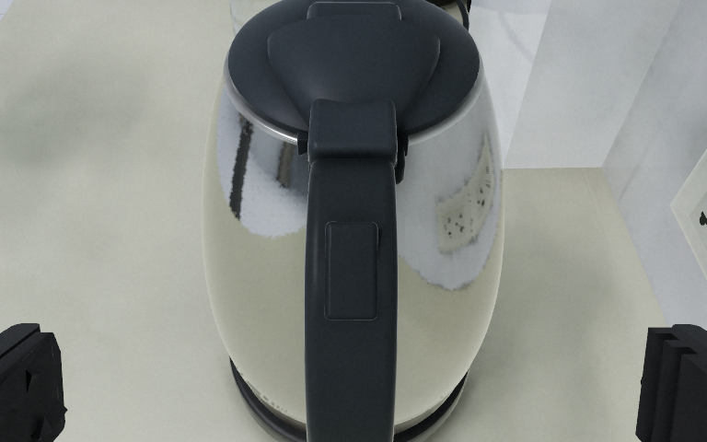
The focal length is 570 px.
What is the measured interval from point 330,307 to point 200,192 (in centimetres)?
34.6

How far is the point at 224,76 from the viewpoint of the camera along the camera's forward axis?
20.9 centimetres

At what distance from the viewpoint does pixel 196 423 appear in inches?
13.78

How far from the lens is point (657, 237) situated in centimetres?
40.4

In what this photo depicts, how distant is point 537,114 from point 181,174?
0.963 feet

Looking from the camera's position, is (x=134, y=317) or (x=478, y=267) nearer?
(x=478, y=267)

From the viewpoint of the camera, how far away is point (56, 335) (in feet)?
1.270

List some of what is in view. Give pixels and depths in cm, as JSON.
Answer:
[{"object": "electric kettle", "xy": [334, 299], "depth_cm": 14.9}]

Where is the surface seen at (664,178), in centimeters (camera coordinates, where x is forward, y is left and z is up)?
(39.5, -21.5, 3.0)

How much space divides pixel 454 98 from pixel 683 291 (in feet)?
0.889

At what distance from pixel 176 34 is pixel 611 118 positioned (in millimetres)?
443

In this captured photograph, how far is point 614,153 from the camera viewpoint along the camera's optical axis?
0.466 metres

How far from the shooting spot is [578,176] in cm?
48.3

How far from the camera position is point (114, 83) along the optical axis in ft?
1.840

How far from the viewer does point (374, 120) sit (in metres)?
0.175

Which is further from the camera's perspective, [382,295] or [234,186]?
[234,186]

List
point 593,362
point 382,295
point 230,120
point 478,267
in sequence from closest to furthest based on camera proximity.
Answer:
point 382,295 < point 230,120 < point 478,267 < point 593,362

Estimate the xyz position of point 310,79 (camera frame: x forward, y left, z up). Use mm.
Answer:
(184, 14, 46)
